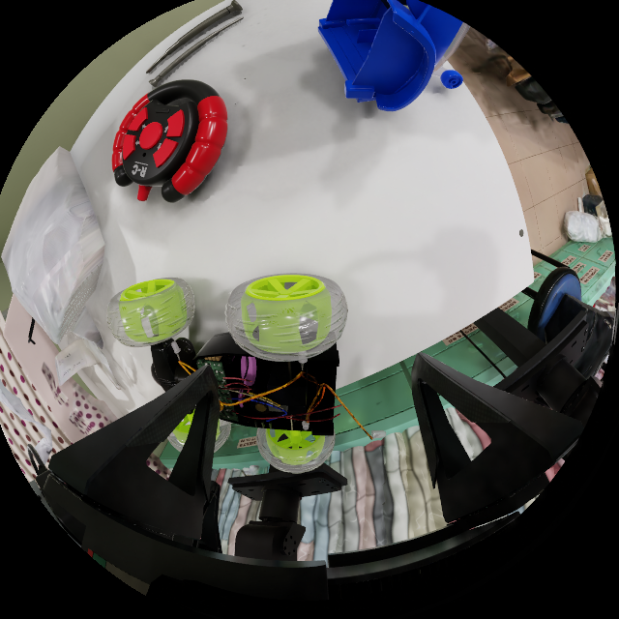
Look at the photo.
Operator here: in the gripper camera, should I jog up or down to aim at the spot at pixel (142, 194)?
up
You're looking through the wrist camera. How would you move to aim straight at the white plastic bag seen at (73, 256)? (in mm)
203 to the left; 56 up
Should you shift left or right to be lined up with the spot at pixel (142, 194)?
left
